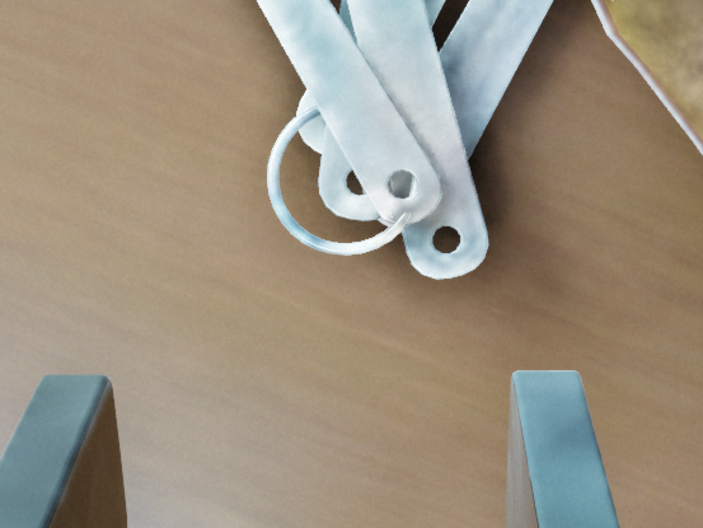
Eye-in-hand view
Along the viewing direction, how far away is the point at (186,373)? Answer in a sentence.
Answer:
The depth is 221 millimeters.
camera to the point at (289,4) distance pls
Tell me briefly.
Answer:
Close to 197 millimeters.
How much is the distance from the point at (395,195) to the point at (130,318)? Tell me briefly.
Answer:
Roughly 50 millimeters.
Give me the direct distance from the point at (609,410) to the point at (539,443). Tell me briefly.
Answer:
96 millimeters or so.
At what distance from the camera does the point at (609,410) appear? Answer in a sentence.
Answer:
Its depth is about 220 millimeters.
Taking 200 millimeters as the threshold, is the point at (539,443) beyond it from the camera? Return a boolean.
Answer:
false
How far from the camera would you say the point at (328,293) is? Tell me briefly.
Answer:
217 millimeters or so.
